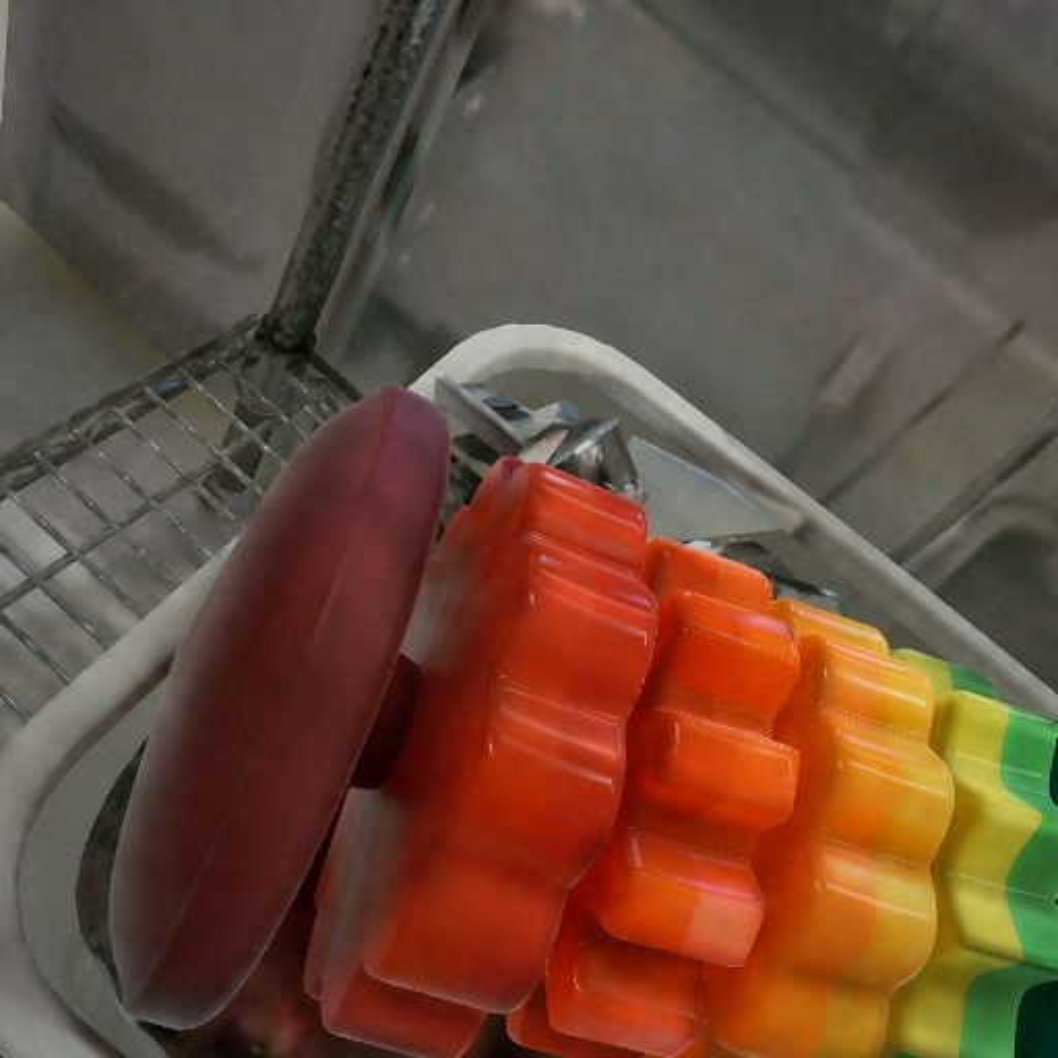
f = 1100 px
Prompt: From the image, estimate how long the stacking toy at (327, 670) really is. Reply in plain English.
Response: Maybe 0.14 m.

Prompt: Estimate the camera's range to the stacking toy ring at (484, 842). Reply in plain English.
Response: 0.21 m or so.

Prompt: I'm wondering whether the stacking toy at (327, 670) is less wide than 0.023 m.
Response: no

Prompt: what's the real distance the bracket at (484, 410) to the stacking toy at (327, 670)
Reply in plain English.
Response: Approximately 0.17 m.

